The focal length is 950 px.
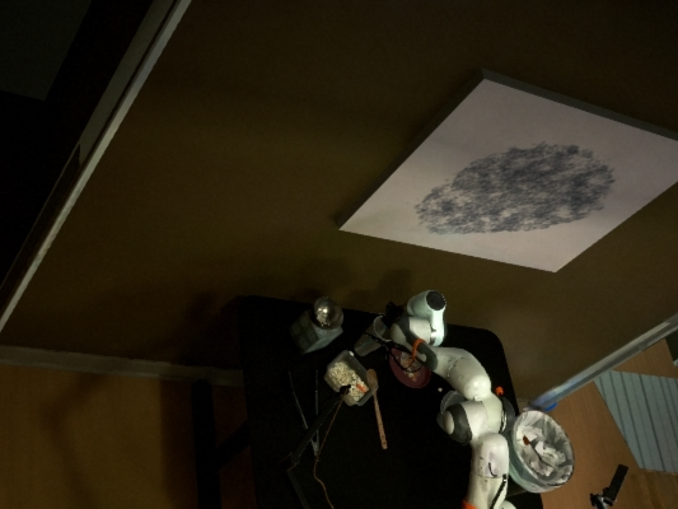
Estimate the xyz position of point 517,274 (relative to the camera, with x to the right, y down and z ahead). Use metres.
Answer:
(0.667, 0.074, 3.541)

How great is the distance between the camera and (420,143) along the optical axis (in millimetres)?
2696

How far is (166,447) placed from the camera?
3686 millimetres

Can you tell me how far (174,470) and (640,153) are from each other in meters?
2.07

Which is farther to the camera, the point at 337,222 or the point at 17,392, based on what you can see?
the point at 17,392

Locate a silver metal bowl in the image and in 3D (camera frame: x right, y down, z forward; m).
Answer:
(325, 303), at (-0.049, 0.172, 3.328)

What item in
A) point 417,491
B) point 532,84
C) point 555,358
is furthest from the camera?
point 555,358

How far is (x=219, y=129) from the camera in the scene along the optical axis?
8.454ft

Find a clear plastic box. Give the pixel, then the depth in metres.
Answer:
[352,365], 3.388 metres

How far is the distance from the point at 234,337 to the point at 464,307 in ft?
2.96

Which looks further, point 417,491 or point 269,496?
point 417,491

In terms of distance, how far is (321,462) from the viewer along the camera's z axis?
10.376 ft

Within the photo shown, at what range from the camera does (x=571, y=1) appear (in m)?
2.34

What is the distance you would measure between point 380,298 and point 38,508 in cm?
141.4

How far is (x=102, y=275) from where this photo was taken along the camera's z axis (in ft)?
10.29

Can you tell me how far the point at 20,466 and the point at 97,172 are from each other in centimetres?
127.7

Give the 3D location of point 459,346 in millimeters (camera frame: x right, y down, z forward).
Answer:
(483, 368, 3781)

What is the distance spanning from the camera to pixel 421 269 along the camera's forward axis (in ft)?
11.16

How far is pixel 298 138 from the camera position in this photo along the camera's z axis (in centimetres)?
265.7
